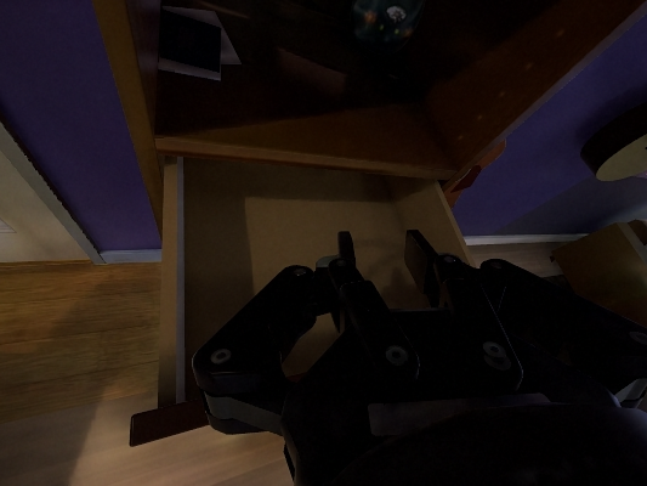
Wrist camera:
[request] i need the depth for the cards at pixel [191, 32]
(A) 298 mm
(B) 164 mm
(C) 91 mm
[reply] A
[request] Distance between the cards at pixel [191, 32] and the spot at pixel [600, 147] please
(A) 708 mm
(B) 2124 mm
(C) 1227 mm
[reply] C
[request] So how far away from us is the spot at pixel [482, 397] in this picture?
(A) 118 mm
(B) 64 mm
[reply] B
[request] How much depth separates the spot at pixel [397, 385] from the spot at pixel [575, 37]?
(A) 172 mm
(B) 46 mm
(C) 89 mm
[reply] A
